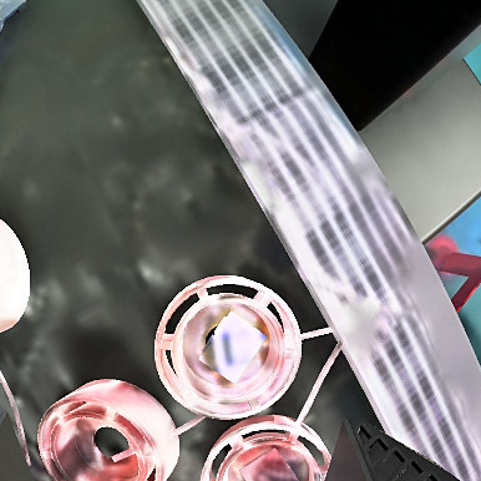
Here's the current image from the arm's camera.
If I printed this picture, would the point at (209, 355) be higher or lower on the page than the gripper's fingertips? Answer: Higher
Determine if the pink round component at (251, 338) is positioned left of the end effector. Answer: No
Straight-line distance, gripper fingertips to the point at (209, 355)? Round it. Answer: About 6 cm
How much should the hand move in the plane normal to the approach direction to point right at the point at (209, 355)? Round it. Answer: Right 1 cm, then down 2 cm
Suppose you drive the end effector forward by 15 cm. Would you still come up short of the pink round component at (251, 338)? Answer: No
